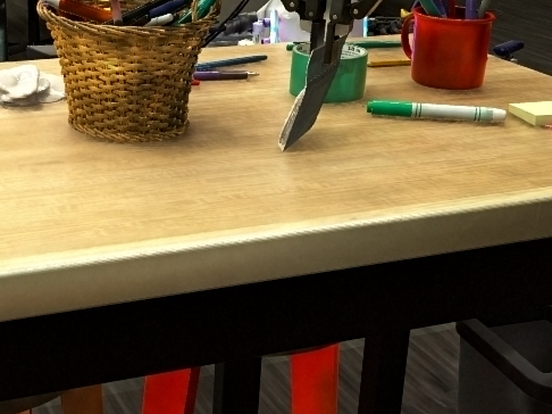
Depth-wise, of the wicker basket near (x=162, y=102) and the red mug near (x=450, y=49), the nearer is the wicker basket.
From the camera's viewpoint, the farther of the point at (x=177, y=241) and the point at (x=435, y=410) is the point at (x=435, y=410).
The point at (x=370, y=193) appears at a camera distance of thirty-four inches.
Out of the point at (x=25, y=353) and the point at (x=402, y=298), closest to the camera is the point at (x=25, y=353).
